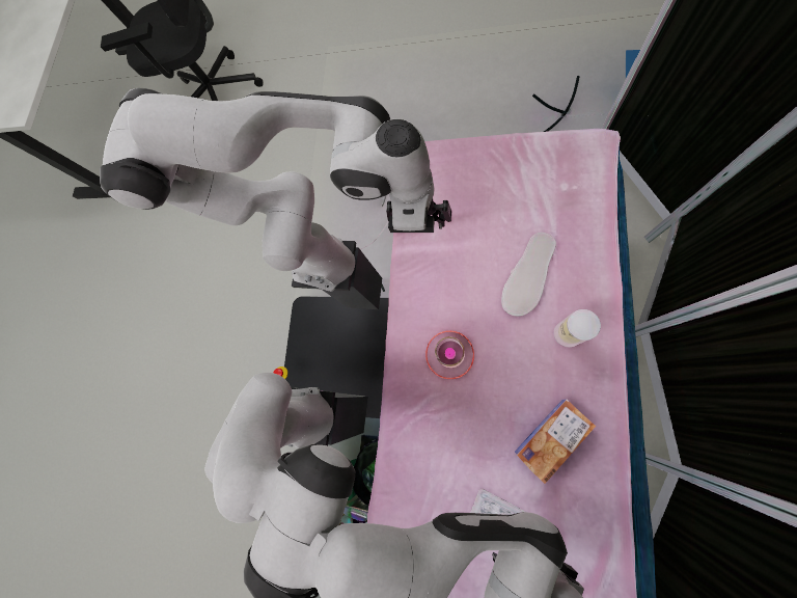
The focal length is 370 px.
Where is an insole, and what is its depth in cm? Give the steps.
Pixel: (537, 254)
Endpoints: (514, 315), (542, 232)
Size in the image = √((542 − 514)² + (315 − 232)²) = 88 px
Actual size ≈ 27.9 cm
Depth = focal length × actual size / size in the image = 370 × 27.9 / 88 = 117.3 cm
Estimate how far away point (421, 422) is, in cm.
108.9
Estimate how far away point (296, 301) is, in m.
1.88
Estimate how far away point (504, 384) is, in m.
1.07
